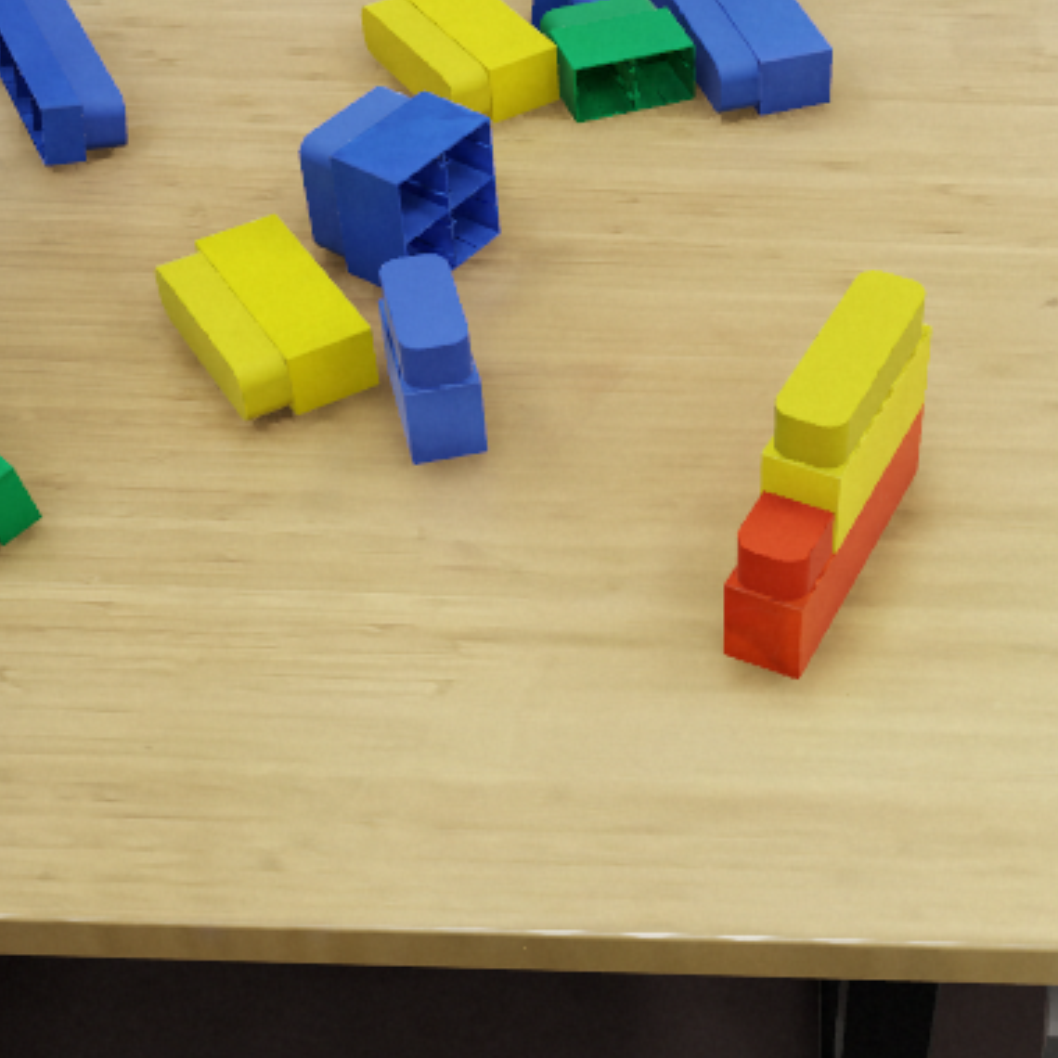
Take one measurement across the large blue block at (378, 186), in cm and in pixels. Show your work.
Real size ≈ 8.4 cm
Opposite edges: (306, 198), (494, 167)
Apparent size = √((494 - 306)² + (198 - 167)²) = 191 px
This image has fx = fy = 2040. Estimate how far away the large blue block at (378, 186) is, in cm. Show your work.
Distance = focal length × real size / apparent size = 2040 × 8.4 / 191 = 89.7 cm
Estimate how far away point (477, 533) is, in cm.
80.5
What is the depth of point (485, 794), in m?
0.71
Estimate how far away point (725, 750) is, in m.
0.73
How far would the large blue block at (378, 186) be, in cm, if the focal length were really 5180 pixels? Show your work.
Distance = focal length × real size / apparent size = 5180 × 8.4 / 191 = 227.8 cm
